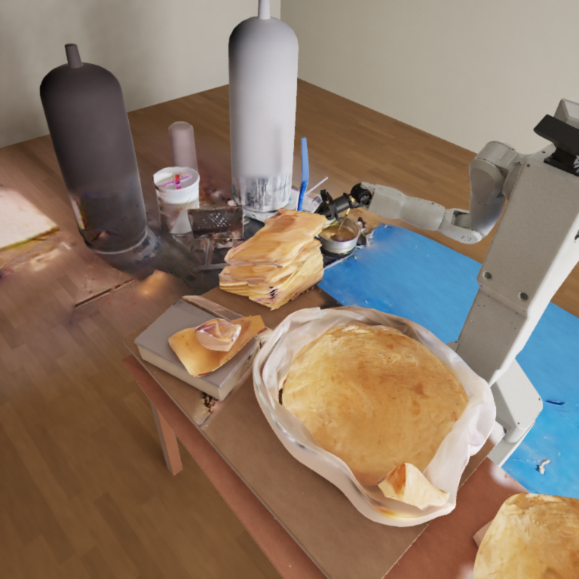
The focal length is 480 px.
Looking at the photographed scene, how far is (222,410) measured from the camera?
149.8cm

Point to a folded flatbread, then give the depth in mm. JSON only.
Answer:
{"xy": [285, 242], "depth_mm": 1819}

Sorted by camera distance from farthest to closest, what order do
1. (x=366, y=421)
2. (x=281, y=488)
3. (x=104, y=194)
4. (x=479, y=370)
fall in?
(x=104, y=194)
(x=479, y=370)
(x=366, y=421)
(x=281, y=488)

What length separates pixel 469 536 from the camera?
129.3 centimetres

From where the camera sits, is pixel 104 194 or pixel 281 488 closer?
pixel 281 488

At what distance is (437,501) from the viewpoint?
119.3 centimetres

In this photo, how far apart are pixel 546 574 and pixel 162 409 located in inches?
43.98

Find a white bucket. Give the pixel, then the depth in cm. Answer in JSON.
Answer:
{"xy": [178, 201], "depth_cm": 326.2}

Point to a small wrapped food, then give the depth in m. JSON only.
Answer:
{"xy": [220, 331], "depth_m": 1.542}

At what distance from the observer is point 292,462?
1383mm

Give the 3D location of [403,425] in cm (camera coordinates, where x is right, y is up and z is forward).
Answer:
(34.0, -40.5, 144.4)

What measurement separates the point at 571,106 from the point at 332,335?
38.33 inches

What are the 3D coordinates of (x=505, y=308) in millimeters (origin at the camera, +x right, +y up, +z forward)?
(701, -62, 1572)

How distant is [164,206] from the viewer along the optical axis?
329.9cm

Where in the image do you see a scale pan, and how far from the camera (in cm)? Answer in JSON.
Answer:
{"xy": [151, 338], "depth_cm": 157.2}

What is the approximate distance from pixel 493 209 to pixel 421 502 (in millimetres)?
956

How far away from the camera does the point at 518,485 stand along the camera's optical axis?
140.2 centimetres

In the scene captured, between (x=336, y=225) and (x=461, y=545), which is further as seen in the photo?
(x=336, y=225)

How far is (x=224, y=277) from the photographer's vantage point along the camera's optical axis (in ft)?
6.088

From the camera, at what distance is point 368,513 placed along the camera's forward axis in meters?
1.200

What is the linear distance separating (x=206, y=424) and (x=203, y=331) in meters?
0.288
